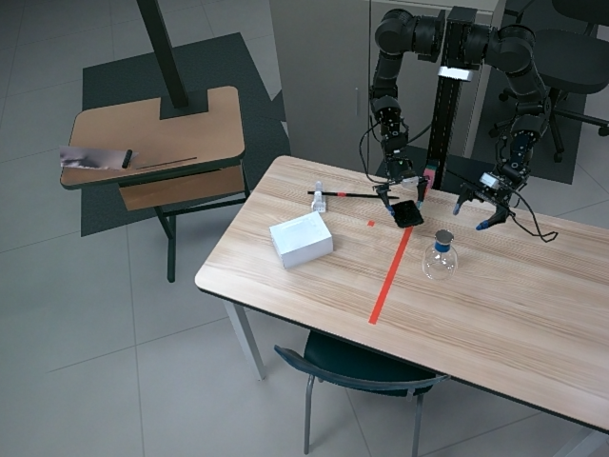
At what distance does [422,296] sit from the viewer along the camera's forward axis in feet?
4.33

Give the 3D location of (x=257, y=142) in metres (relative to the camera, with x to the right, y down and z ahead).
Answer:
(-0.287, -0.525, 2.944)

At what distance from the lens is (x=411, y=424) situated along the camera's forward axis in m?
1.80

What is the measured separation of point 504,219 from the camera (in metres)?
1.26

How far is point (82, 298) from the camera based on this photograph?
230.5 centimetres

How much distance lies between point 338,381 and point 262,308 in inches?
12.85

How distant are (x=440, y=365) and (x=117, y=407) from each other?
1.37 metres

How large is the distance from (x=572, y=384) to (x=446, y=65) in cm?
85.1

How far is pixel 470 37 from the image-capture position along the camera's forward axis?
3.992 ft

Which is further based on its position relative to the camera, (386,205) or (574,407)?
(386,205)

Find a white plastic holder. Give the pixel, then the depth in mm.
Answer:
[320,198], 1543 mm

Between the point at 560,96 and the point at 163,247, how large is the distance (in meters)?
2.39

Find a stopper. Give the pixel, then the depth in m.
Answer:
[444,246], 1.252 m

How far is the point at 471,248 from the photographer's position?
1.41 m

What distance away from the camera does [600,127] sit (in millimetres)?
2695

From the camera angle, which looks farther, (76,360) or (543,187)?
(543,187)

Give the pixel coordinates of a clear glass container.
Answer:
[442,265]

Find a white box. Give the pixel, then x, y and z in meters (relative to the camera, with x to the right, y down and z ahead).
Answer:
(303, 238), at (-0.004, 0.029, 1.389)

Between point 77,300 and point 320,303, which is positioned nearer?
point 320,303

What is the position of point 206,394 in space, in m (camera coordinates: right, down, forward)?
(-0.396, 0.667, 1.941)

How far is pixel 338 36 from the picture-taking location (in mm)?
2005
